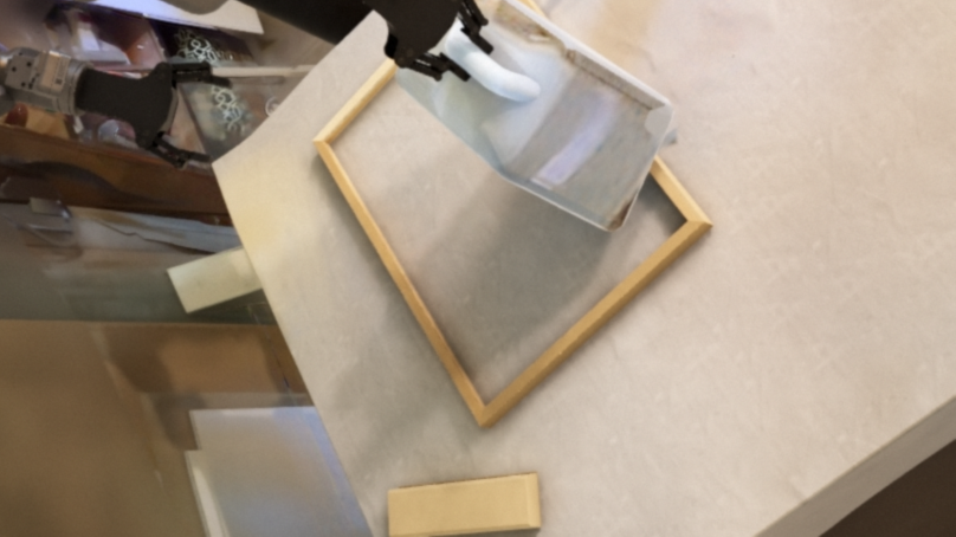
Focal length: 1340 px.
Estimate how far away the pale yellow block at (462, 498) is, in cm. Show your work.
True span ≈ 5.3 cm
Opposite edges: (461, 479), (466, 533)
Span in the image = sqrt((466 - 461)^2 + (533 - 479)^2) = 54 px
Depth = focal length * true span / span in the image = 1340 * 5.3 / 54 = 131.5 cm
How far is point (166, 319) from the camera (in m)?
2.329
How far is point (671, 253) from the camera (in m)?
1.286
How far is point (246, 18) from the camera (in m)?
3.079
